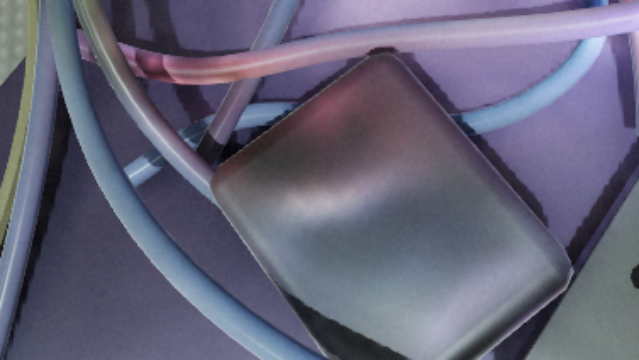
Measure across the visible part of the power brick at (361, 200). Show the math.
Physical size ≈ 6.1 cm
Edges: (291, 113), (486, 353)
Size in pixels = √((486 - 291)² + (353 - 113)²) = 309 px
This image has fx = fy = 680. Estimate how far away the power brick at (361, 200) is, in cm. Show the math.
Distance from the camera = focal length × physical size / size in pixels = 680 × 6.1 / 309 = 13.4 cm
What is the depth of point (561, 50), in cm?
17.5
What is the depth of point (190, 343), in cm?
16.3
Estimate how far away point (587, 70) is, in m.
0.169
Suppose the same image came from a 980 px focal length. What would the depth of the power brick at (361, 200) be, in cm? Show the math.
Distance from the camera = focal length × physical size / size in pixels = 980 × 6.1 / 309 = 19.3 cm
